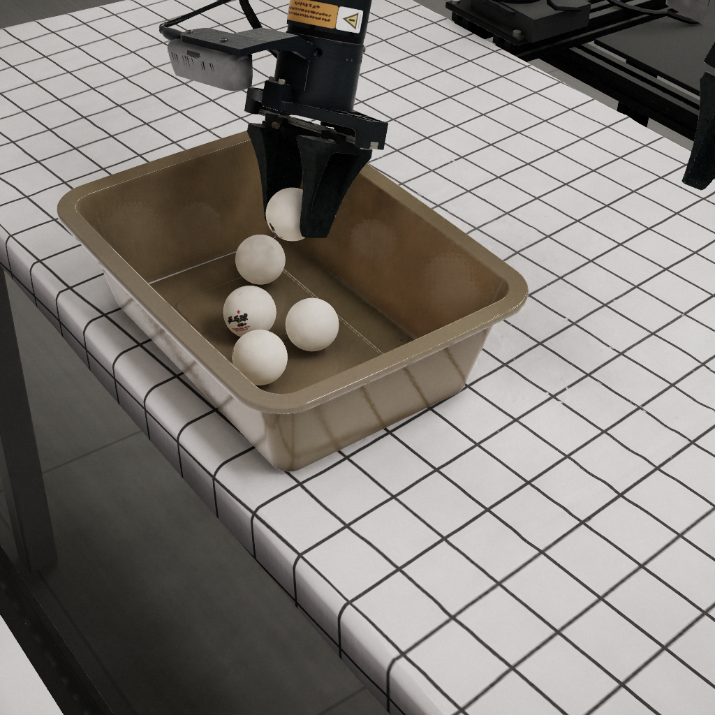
Query: The white table tennis ball at column 248, row 309 and the spot at column 105, row 448: which is further from the camera?
Result: the spot at column 105, row 448
Query: By what amount is the spot at column 129, row 167 deeper than the spot at column 565, row 685 in metres?
Result: 0.428 m
Query: Pick the farther one: the spot at column 488, row 165 or the spot at column 372, row 677.
Result: the spot at column 488, row 165
Query: What's the depth of the spot at column 193, row 412 in this frame in metres?
Result: 0.838 m
Query: Find the depth of the spot at column 311, row 447. [metres]
Result: 0.782 m
